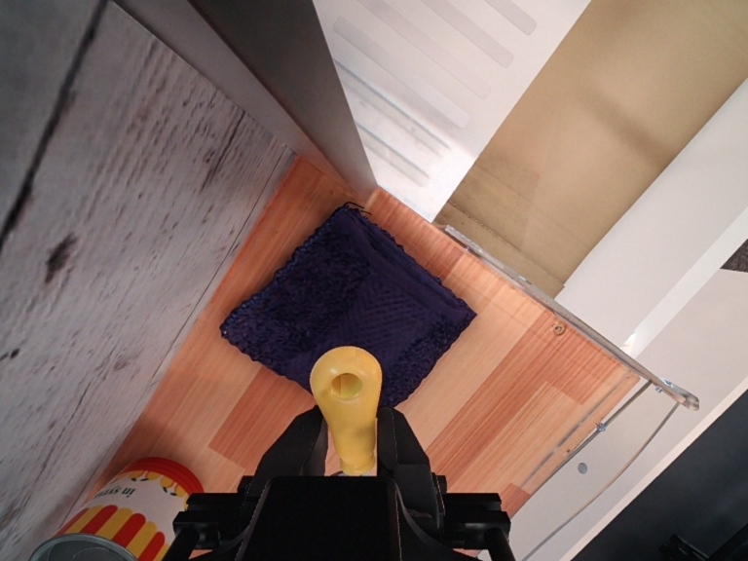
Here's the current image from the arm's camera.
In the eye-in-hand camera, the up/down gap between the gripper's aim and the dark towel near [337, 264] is 6.7 cm up.
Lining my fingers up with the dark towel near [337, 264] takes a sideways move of 1.0 cm left.
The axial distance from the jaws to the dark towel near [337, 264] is 4.2 cm.
